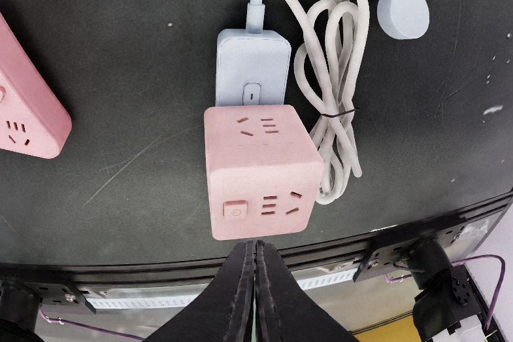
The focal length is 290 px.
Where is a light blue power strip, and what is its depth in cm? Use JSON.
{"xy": [255, 49], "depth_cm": 16.2}
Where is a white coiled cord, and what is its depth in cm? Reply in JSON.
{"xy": [306, 28], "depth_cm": 16.7}
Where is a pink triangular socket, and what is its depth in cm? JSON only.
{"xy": [10, 110], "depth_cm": 14.4}
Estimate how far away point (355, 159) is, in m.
0.207
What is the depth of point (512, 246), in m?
0.439
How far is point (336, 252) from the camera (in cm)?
37.6
